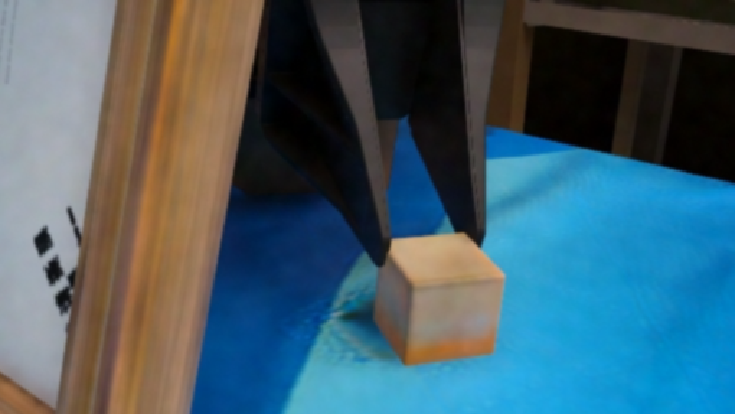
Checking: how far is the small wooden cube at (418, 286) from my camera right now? Roughly 23.8 cm from the viewpoint.
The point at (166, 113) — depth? Looks like 14.0 cm.
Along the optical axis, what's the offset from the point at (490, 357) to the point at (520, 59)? That's about 98.6 cm.
